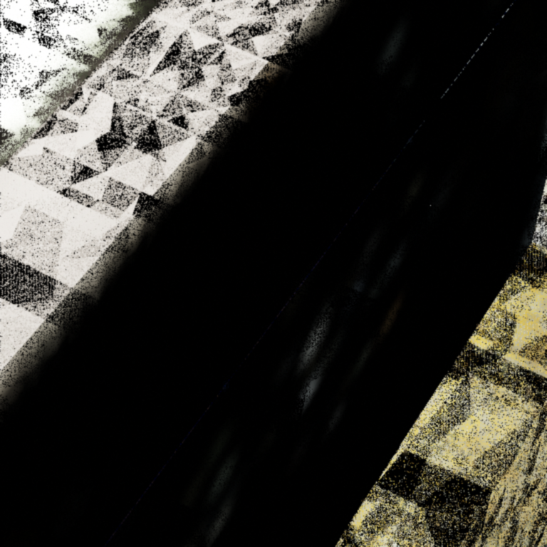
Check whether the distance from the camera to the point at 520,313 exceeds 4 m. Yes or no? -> Yes
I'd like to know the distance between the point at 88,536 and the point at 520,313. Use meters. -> 2.67
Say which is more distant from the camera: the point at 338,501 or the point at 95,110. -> point at 338,501
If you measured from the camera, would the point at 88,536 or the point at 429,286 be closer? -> point at 88,536
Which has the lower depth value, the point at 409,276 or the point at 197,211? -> point at 197,211
